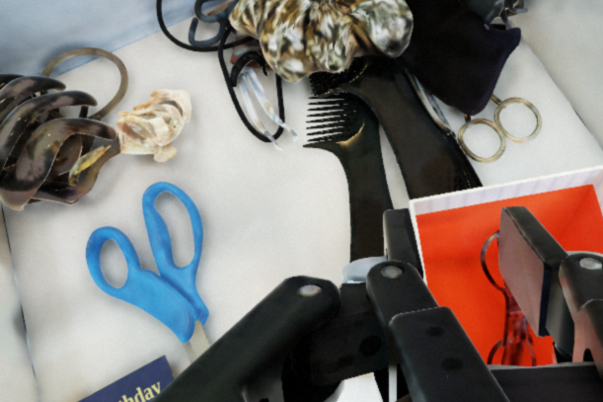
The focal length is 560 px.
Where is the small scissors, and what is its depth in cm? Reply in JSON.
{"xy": [500, 104], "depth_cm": 31.2}
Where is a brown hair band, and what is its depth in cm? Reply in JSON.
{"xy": [123, 77], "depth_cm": 35.1}
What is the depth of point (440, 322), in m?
0.095
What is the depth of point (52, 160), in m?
0.298
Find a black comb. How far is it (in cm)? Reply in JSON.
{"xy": [424, 173], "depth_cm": 29.7}
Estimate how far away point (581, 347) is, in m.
0.102
